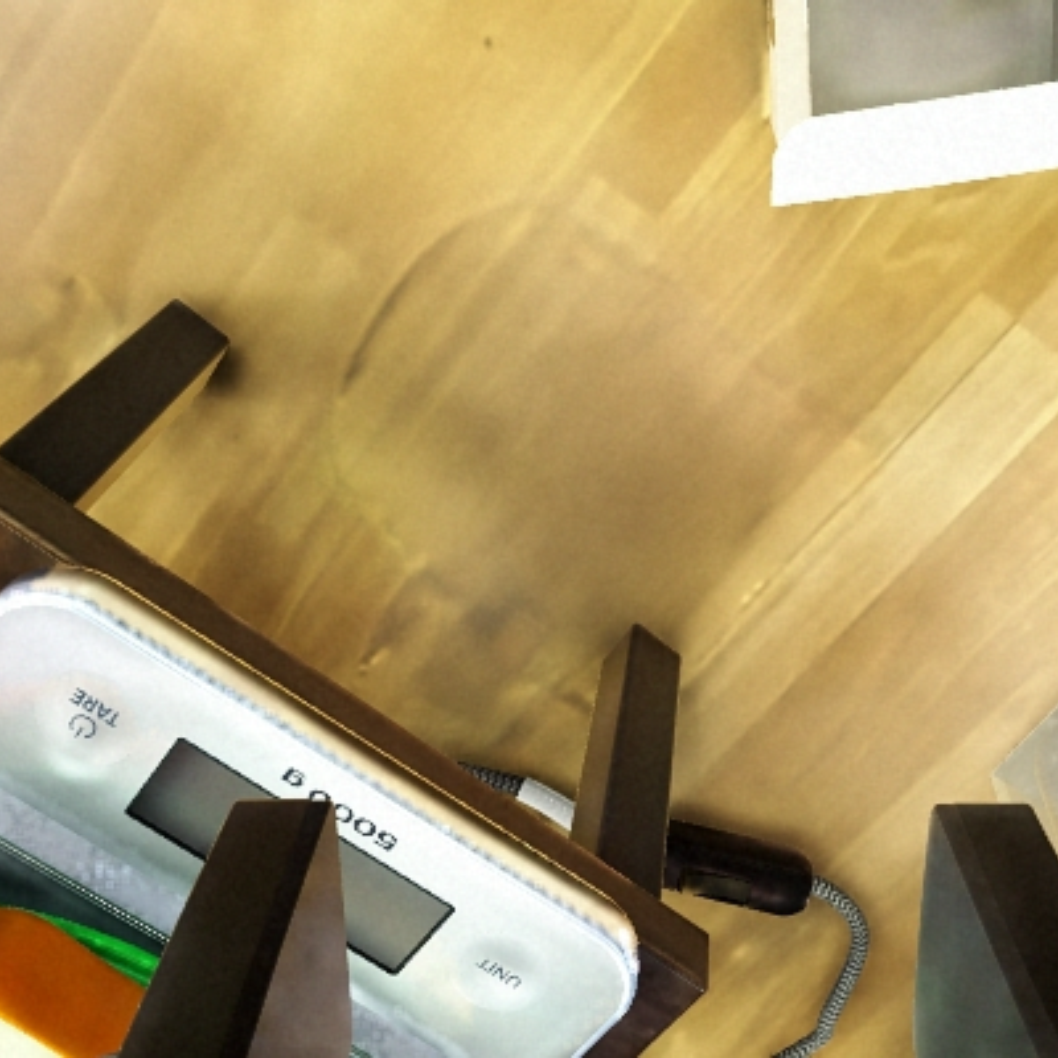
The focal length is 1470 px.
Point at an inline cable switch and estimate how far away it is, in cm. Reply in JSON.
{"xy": [786, 887], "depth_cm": 46.4}
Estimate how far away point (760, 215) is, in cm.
39.1
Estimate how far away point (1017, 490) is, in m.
0.418
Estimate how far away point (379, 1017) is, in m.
0.304
